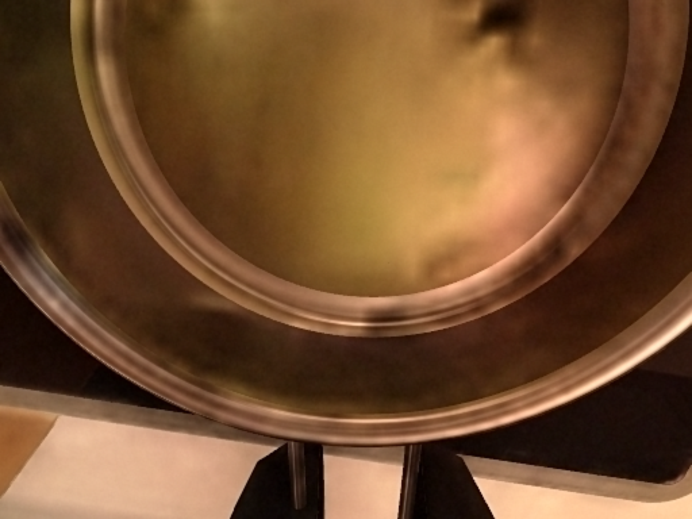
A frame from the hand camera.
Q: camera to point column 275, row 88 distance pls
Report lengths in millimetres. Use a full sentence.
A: Point column 275, row 88 appears at a camera distance of 88 mm.
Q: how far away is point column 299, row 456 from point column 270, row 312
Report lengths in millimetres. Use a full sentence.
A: In the real scene, point column 270, row 312 and point column 299, row 456 are separated by 26 mm, point to point.
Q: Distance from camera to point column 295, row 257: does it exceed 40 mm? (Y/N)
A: Y
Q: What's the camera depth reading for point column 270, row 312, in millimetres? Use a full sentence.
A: The z-distance from the camera to point column 270, row 312 is 101 mm.
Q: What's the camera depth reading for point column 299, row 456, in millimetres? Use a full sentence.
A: In camera coordinates, point column 299, row 456 has a depth of 86 mm.
